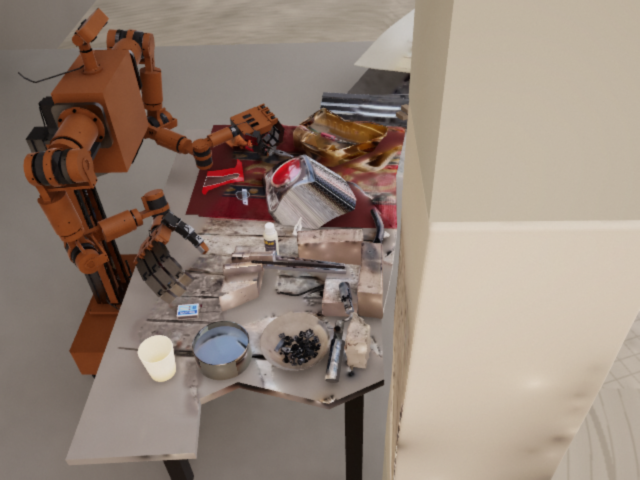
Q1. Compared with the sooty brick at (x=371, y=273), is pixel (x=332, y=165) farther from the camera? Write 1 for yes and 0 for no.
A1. 1

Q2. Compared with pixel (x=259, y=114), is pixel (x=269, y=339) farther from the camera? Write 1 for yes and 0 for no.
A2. 0

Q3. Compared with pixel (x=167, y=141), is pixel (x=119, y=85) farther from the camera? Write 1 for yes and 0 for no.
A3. 0

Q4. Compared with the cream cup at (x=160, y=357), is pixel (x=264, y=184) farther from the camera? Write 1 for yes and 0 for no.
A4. 1

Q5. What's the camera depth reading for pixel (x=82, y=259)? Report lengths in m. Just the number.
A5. 1.82

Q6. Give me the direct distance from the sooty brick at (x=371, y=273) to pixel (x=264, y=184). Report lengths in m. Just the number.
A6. 0.74

